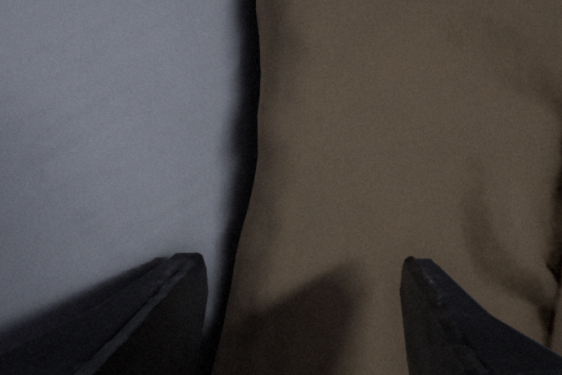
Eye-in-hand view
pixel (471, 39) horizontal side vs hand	right
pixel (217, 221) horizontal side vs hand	left
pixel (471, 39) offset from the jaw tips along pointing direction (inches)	2.6
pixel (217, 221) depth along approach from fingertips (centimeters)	1.5
